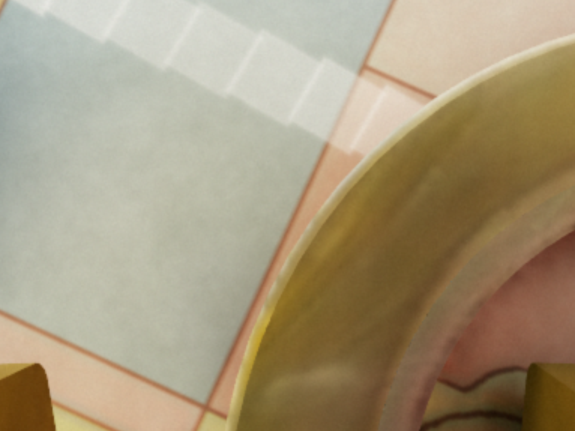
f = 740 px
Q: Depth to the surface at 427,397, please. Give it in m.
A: Depth: 0.082 metres.
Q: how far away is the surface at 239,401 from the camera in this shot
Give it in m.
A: That's 0.084 metres.
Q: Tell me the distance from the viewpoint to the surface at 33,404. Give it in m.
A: 0.096 metres or so.
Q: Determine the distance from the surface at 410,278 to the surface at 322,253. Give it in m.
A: Roughly 0.010 metres.
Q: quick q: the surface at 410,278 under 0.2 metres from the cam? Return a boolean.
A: true
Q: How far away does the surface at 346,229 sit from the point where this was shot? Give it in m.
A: Roughly 0.085 metres.
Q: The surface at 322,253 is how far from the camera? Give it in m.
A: About 0.085 metres from the camera.
